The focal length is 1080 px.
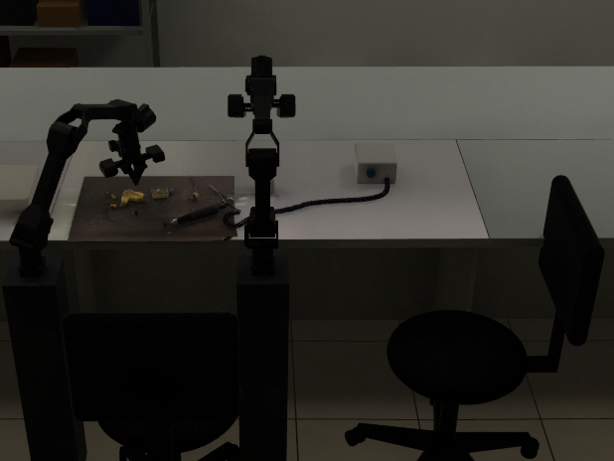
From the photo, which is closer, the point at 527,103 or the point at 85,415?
the point at 85,415

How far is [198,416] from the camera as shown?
2547 mm

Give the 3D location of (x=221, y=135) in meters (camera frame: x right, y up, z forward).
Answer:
(-0.285, 0.314, 3.584)

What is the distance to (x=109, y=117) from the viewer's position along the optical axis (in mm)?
2972

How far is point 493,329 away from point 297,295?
3.101ft

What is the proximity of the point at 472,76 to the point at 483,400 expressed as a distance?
151.4 cm

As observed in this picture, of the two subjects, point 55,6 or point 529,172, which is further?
point 55,6

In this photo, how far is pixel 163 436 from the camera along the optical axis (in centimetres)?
258.3

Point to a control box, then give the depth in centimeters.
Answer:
(383, 165), 328.7 centimeters

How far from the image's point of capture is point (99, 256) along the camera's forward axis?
148.55 inches

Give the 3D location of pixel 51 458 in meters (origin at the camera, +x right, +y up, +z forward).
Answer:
(-0.759, -0.676, 3.159)

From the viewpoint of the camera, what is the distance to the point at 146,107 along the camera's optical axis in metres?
3.130

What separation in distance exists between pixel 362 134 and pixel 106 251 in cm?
98.0

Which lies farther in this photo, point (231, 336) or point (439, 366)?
point (439, 366)

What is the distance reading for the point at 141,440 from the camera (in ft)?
8.956

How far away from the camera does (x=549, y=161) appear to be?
3.476 meters

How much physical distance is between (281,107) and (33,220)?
736 millimetres

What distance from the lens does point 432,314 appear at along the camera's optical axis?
10.523ft
